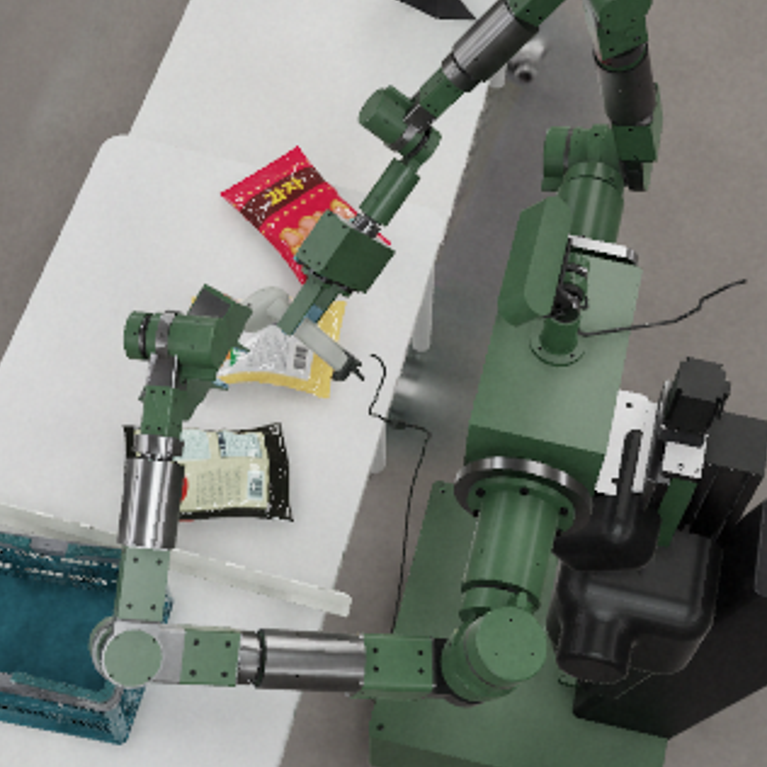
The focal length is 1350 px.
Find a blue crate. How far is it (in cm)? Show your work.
Pixel: (6, 632)
Endpoints: (2, 723), (39, 536)
Size in the image = √((39 − 2)² + (723 − 536)²) = 191 px
Real size ≈ 25.9 cm
Depth = focal length × real size ÷ size in the image = 1350 × 25.9 ÷ 191 = 183.1 cm
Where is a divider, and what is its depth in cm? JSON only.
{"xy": [183, 561], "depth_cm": 189.4}
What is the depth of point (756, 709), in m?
2.65
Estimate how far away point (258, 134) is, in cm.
231.9
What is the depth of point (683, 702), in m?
2.19
